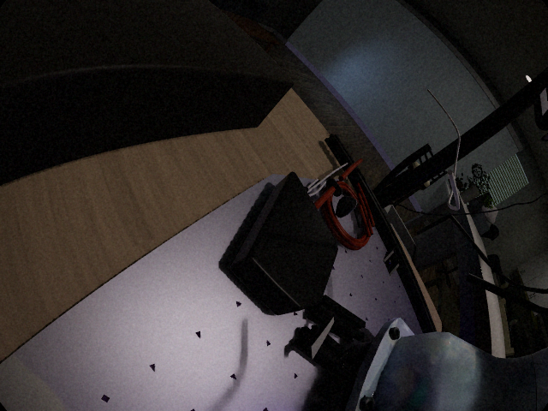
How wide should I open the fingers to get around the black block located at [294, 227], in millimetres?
~79 mm

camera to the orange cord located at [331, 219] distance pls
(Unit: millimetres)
~272 mm

